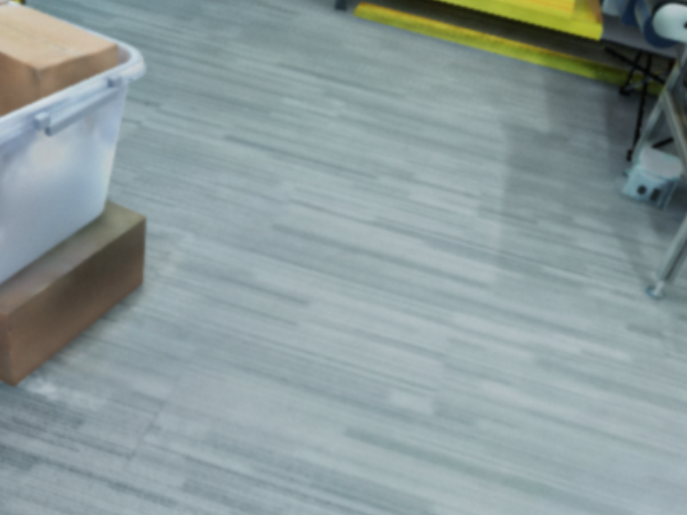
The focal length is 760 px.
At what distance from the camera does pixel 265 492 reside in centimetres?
129.7

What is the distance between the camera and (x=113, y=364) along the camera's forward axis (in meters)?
1.466

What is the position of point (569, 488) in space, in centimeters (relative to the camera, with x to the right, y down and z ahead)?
(41.7, 42.6, 139.9)

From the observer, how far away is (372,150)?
2269 mm

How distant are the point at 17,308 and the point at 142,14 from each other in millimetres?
1800

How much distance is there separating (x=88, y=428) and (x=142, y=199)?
71.0 centimetres

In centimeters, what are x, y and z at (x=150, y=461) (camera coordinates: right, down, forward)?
(-32.8, 34.8, 131.0)

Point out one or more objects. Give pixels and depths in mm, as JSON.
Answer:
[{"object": "carton", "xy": [66, 307], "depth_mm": 1427}]

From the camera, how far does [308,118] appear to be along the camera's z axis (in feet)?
7.754

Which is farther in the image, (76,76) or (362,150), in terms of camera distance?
(362,150)

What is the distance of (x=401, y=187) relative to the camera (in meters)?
2.130

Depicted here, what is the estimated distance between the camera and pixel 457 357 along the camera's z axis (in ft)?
5.335

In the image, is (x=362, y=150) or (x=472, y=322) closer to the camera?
(x=472, y=322)

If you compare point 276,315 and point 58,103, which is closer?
point 58,103

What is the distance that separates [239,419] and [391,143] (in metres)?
1.167

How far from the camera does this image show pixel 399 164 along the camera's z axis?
2232mm

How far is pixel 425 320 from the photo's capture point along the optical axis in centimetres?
170.4

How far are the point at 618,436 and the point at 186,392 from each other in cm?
85.7
